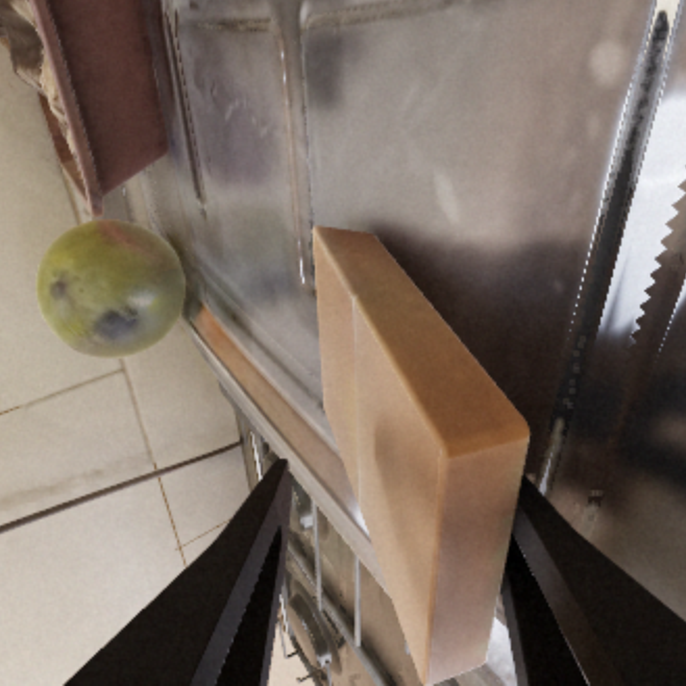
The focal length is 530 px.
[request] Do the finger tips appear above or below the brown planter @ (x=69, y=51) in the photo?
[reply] Below
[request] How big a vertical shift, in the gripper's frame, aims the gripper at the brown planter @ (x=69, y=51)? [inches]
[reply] 3.0 inches up
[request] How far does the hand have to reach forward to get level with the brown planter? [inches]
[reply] Roughly 8.4 inches
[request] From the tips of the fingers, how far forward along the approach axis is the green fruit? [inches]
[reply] Roughly 8.4 inches
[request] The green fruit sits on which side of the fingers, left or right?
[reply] Left
